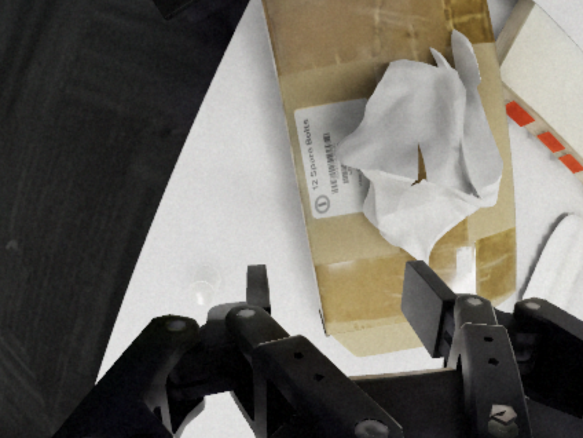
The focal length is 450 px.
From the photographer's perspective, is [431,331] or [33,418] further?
[33,418]

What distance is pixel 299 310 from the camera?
378 millimetres

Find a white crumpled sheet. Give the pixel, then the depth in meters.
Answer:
(431, 103), 0.254 meters

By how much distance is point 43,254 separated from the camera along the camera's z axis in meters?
1.081

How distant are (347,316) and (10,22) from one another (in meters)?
1.147

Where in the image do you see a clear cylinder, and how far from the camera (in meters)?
(212, 278), 0.342 meters

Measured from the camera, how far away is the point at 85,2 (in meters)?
0.939

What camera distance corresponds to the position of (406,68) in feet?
0.869

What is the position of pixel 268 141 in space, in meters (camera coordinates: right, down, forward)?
(-0.017, -0.060, 0.343)

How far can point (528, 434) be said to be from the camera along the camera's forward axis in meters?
0.065

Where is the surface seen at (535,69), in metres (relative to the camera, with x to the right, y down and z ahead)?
(0.192, -0.115, 0.300)

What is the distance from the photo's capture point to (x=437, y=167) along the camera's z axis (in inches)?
8.51

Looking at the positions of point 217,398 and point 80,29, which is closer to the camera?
point 217,398

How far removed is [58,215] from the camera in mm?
1060

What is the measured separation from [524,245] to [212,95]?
307mm

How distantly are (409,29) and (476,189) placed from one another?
5.01 inches

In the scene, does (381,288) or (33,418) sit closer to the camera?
(381,288)

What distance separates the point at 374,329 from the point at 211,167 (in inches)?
7.03

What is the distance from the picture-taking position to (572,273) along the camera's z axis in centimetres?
38.4
